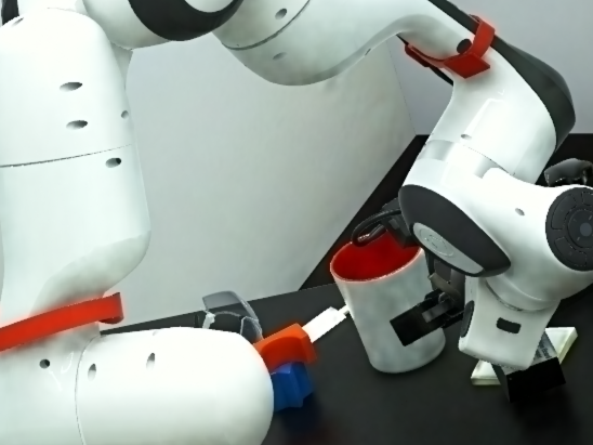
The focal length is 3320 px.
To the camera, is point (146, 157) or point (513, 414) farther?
point (146, 157)

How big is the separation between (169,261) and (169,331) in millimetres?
2036

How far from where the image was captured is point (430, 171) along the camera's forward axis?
8.966 feet

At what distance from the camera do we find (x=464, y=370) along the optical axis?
3079 millimetres

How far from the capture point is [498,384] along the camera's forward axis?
9.974ft

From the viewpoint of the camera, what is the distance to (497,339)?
9.276 feet

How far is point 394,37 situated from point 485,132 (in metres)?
2.28

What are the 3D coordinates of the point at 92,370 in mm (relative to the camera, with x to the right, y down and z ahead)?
(-152, 110, 2473)

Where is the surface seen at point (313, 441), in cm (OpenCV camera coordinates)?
(1.5, 20.0, 305.1)

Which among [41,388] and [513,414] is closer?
[41,388]

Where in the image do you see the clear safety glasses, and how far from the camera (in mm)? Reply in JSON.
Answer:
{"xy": [229, 299], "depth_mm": 3280}

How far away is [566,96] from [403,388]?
16.91 inches

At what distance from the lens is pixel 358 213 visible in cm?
494.1

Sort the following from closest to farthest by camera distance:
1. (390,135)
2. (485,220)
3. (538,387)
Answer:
1. (485,220)
2. (538,387)
3. (390,135)

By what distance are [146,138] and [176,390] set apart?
80.28 inches

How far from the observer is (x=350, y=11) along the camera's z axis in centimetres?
261.6

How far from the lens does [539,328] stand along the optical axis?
9.301 feet

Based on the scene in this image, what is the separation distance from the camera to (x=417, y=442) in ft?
9.83
